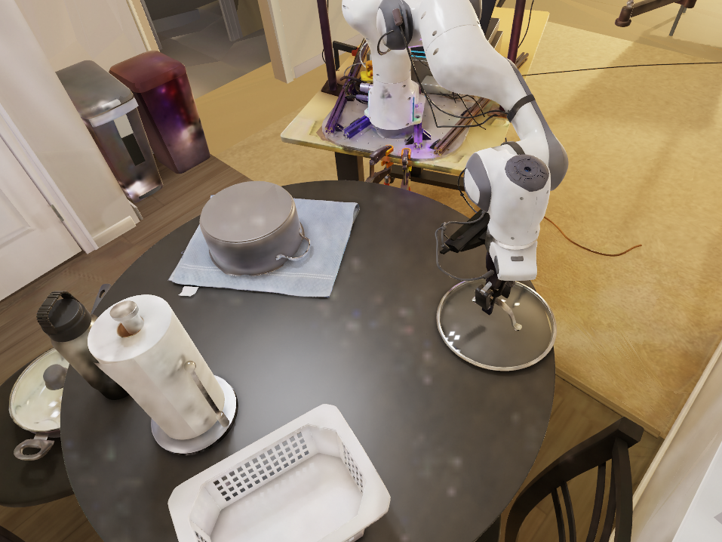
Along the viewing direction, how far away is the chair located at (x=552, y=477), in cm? Approx. 93.2 centimetres.
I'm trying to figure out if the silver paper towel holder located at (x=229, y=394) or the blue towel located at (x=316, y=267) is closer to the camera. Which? The silver paper towel holder.
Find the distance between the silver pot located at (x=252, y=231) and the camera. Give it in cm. Approx. 114.6 centimetres.
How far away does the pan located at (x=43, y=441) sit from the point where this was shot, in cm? Approx. 116.6 centimetres.
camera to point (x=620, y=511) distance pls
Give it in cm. Approx. 68.7 centimetres.
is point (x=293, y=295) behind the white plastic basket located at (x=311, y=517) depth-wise Yes.
